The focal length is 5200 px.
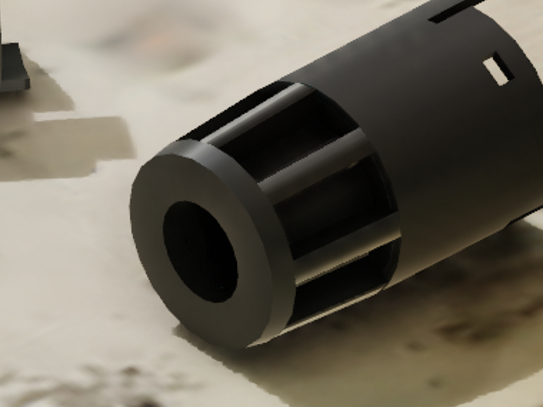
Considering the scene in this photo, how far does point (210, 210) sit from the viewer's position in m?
0.510

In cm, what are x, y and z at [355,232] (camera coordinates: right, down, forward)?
(0.8, 0.3, 51.2)

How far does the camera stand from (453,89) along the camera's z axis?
20.52 inches

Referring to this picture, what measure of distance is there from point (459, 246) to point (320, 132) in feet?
0.066

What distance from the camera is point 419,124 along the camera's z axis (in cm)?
51.7

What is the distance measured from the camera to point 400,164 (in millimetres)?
515

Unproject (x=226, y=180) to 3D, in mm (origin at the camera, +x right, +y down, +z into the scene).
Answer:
(-4, -2, 507)

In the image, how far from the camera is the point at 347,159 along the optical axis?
0.512m

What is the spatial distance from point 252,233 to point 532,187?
0.118 ft

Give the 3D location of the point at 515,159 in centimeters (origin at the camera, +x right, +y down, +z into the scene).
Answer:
(2.5, -0.4, 52.4)

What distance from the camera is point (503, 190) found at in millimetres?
525

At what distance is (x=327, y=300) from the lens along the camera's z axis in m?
0.517

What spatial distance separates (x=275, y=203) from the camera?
50.7cm

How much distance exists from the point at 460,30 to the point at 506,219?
20 mm

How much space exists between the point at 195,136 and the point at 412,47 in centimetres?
2.4

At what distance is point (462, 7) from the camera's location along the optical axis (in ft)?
1.743

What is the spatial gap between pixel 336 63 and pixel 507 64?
18 millimetres
